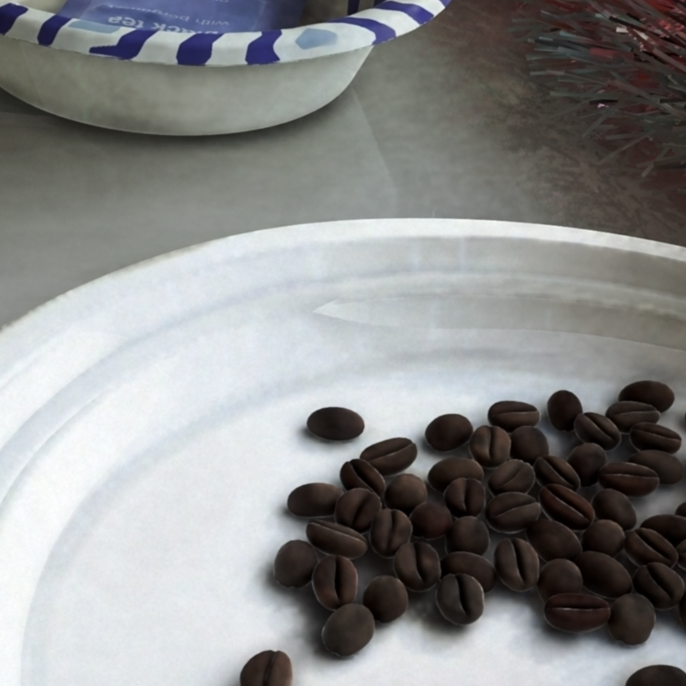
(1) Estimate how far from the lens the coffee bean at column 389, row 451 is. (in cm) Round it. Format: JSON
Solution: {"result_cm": 30}
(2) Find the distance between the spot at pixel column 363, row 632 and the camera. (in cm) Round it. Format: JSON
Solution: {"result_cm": 26}
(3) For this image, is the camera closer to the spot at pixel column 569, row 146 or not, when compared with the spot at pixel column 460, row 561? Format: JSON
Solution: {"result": false}
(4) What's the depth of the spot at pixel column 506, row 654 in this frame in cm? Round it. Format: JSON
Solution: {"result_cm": 26}
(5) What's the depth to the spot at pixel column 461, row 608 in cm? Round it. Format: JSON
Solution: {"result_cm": 26}
